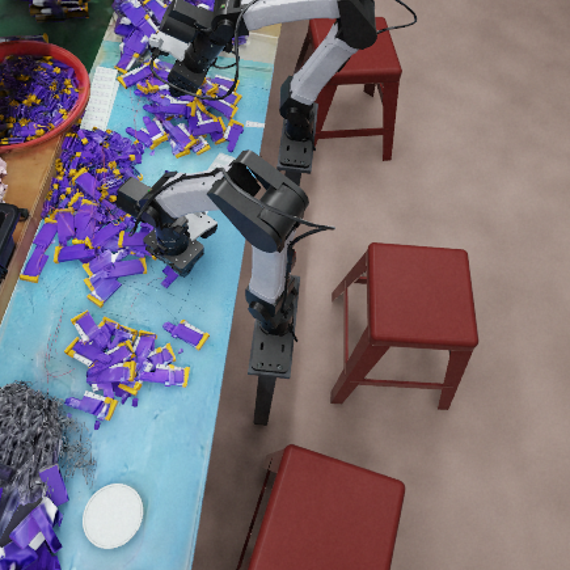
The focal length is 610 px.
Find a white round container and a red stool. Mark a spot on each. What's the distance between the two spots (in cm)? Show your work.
White round container: pixel (113, 515), depth ≈ 99.3 cm
Red stool: pixel (305, 564), depth ≈ 124.7 cm
Offset across the image ≈ 38.3 cm
Depth offset = 124.7 − 99.3 = 25.4 cm
Total distance = √(offset across the image² + depth offset²) = √(38.3² + 25.4²) = 46.0 cm
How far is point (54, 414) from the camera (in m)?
1.044
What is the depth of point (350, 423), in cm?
185.0
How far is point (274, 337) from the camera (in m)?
1.172
